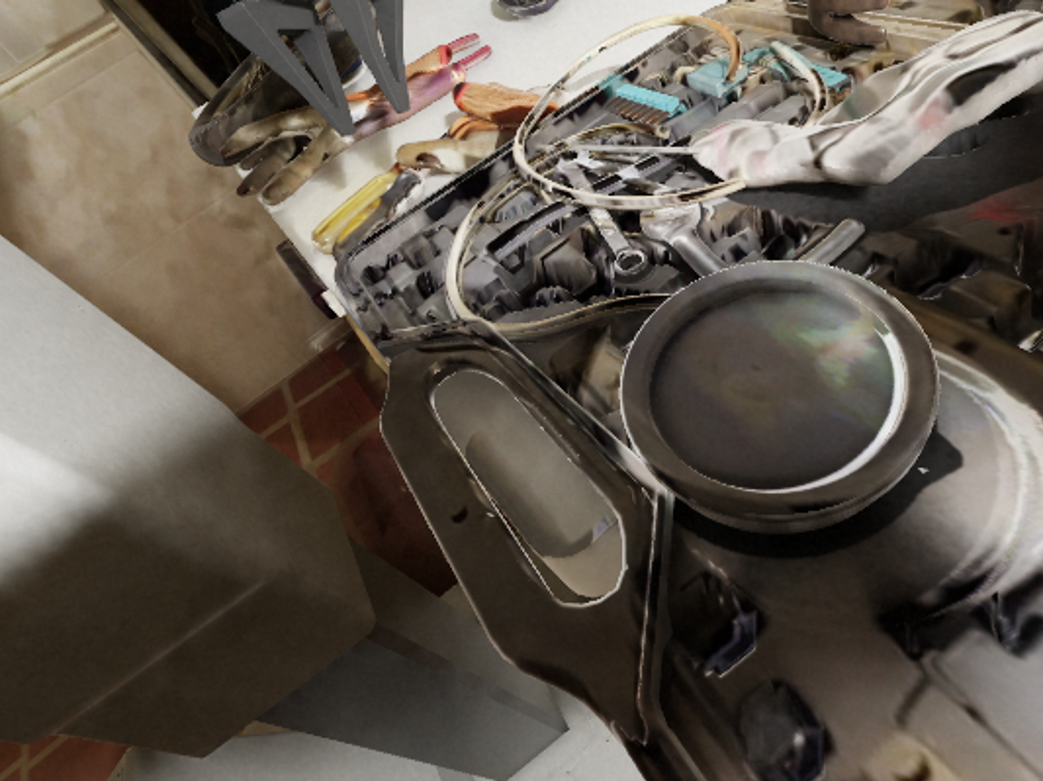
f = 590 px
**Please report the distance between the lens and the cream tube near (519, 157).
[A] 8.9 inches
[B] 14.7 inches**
B

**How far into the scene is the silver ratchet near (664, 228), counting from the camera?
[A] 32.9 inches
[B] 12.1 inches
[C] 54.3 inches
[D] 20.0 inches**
B

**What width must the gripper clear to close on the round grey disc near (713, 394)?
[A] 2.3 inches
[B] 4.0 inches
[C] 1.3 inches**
B

